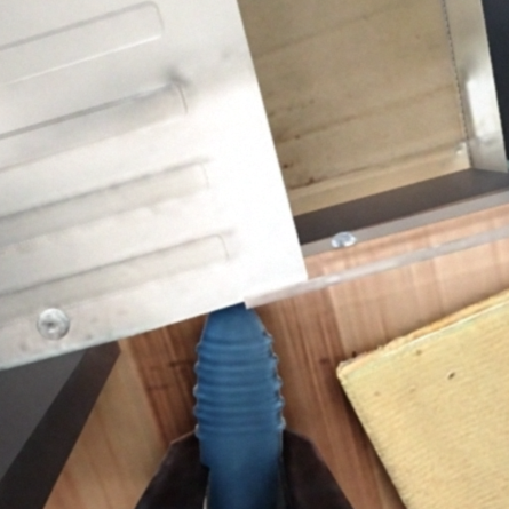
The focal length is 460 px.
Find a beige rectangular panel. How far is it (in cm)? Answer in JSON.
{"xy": [476, 102], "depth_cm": 19.4}
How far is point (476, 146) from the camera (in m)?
0.20
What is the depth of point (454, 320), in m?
0.13
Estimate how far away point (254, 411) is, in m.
0.12
